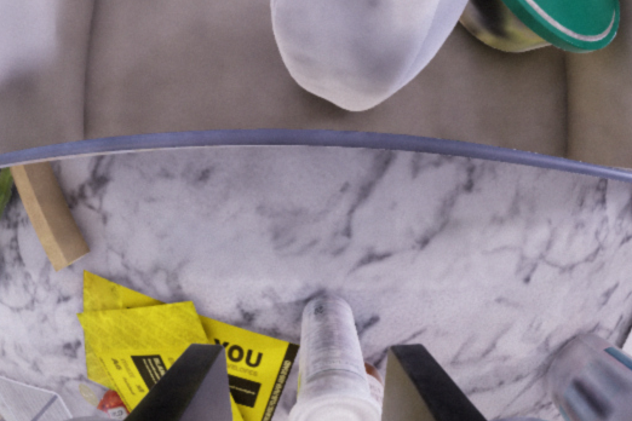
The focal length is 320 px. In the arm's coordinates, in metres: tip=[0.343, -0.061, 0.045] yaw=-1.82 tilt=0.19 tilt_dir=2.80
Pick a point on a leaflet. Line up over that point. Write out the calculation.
Leaflet: at (251, 369)
Going straight down, the gripper lands at: (309, 238)
Offset right in the picture ≈ -0.037 m
Offset up in the picture ≈ -0.089 m
Picture right, in the arm's axes = (cos(yaw), sin(yaw)) = (cos(-1.82), sin(-1.82)) = (-0.247, -0.969)
Picture up, in the arm's axes = (-sin(yaw), cos(yaw)) = (0.969, -0.247)
Move = offset right × picture right + offset up × picture up = -0.037 × (-0.247, -0.969) + (-0.089) × (0.969, -0.247) = (-0.077, 0.058) m
Target = tip + move = (0.343, -0.061) + (-0.077, 0.058) = (0.266, -0.003) m
Length of the move = √((-0.077)² + 0.058²) = 0.096 m
Lined up before the move (within 0.02 m)? 0.096 ≥ 0.02, so no
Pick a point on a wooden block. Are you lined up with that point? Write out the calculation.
Wooden block: at (64, 241)
Going straight down, the gripper lands at: (309, 238)
Offset right in the picture ≈ -0.149 m
Offset up in the picture ≈ 0.001 m
Picture right, in the arm's axes = (cos(yaw), sin(yaw)) = (cos(-1.82), sin(-1.82)) = (-0.247, -0.969)
Picture up, in the arm's axes = (-sin(yaw), cos(yaw)) = (0.969, -0.247)
Move = offset right × picture right + offset up × picture up = -0.149 × (-0.247, -0.969) + 0.001 × (0.969, -0.247) = (0.038, 0.144) m
Target = tip + move = (0.343, -0.061) + (0.038, 0.144) = (0.381, 0.083) m
Length of the move = √(0.038² + 0.144²) = 0.149 m
Lined up (within 0.02 m)? 0.149 ≥ 0.02, so no
